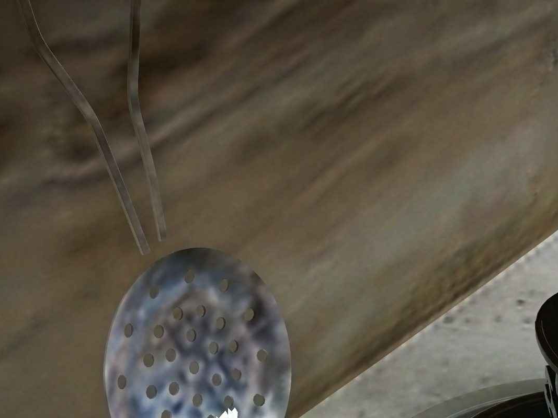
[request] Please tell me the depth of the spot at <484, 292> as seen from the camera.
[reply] about 11.0 inches
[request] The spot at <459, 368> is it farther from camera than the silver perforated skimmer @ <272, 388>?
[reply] yep
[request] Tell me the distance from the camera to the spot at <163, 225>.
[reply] about 5.9 inches
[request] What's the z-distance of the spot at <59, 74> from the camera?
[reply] about 5.1 inches
